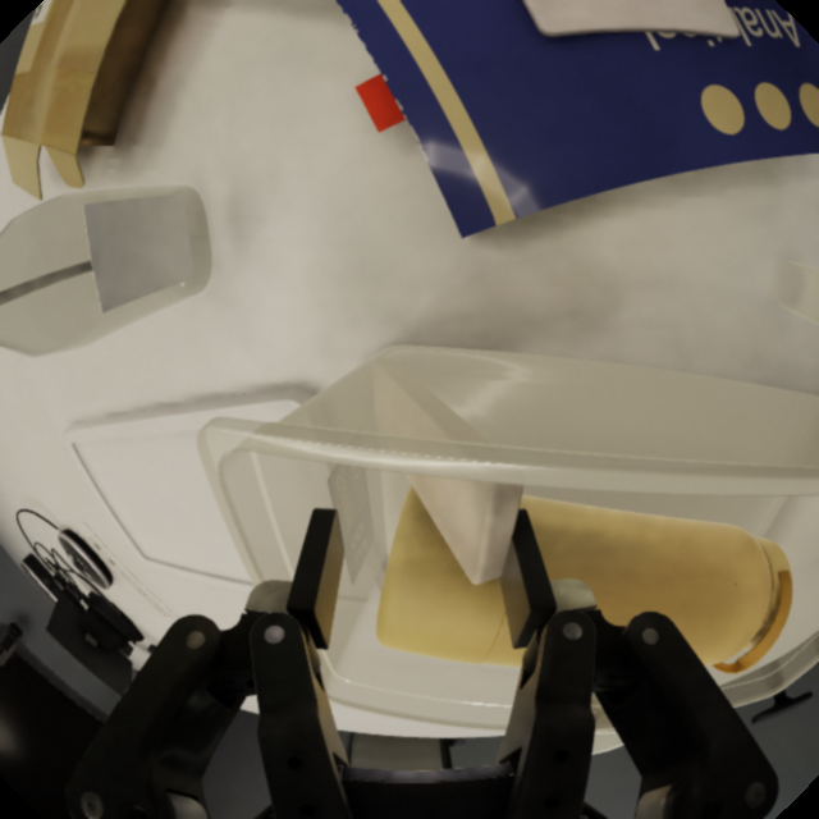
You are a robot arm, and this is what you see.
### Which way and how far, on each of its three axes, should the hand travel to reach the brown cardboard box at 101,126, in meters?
You'd move 0.191 m to the left, 0.175 m up and 0.114 m forward.

